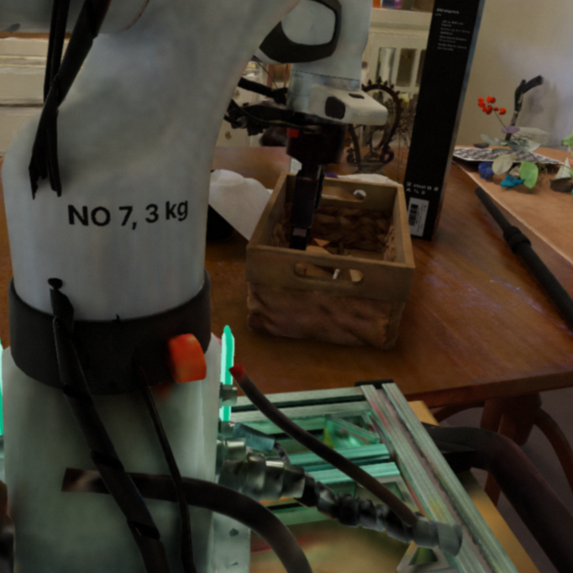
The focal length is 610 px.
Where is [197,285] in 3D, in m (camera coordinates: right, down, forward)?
(-0.053, -0.001, 0.362)

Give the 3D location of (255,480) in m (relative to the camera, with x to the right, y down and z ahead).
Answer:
(-0.018, 0.113, 0.361)

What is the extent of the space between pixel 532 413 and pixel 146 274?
4.437 feet

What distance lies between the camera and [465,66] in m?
0.931

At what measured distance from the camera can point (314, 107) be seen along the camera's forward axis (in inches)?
28.23

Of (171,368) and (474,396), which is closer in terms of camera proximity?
(171,368)

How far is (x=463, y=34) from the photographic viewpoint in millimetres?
913

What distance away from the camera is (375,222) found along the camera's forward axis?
3.186 feet

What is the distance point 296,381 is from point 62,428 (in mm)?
376

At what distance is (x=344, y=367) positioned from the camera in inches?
27.77

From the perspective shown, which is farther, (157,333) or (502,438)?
(502,438)

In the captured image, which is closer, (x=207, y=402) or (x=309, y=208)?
(x=207, y=402)

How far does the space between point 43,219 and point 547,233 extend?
104.8cm

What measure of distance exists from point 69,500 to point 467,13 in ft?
2.852

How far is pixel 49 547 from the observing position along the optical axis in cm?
30.2

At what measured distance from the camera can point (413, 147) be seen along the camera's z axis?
1011 millimetres

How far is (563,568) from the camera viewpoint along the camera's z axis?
42.9 cm
